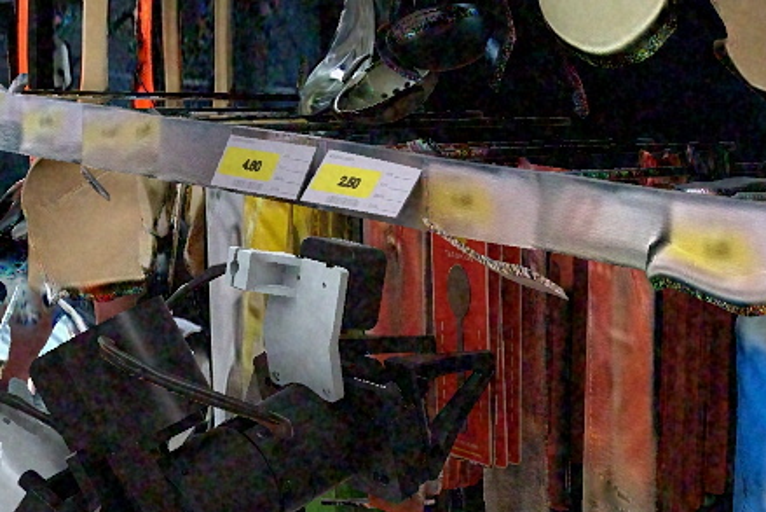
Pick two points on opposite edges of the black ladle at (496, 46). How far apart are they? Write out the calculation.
Physical span: about 10.2 cm
Edges: (384, 22), (572, 63)
Span in the image = sqrt((572 - 384)^2 + (63 - 22)^2) = 192 px
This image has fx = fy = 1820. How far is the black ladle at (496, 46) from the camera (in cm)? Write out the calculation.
Distance = focal length * physical span / span in the image = 1820 * 10.2 / 192 = 96.7 cm
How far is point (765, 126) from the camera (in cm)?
113.2
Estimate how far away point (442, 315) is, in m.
1.01
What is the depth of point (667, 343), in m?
0.97
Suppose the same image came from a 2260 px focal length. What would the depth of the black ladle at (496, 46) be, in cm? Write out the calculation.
Distance = focal length * physical span / span in the image = 2260 * 10.2 / 192 = 120.1 cm
